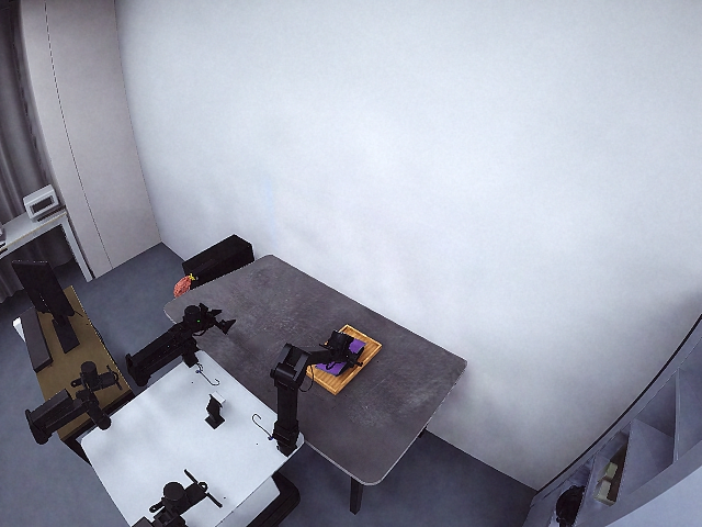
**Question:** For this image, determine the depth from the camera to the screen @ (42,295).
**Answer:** Estimated at 1.4 m.

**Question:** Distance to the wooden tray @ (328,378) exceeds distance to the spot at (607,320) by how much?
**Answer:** 0.4 m farther.

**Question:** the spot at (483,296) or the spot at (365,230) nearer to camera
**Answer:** The spot at (483,296) is closest.

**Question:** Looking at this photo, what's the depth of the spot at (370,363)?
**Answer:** Close to 1.5 m.

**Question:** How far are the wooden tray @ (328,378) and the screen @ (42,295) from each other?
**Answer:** Roughly 1.5 m in a straight line.

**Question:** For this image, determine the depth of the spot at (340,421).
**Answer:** It's 1.3 m away.

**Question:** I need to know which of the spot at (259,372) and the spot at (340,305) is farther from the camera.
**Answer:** Looks like the spot at (340,305).

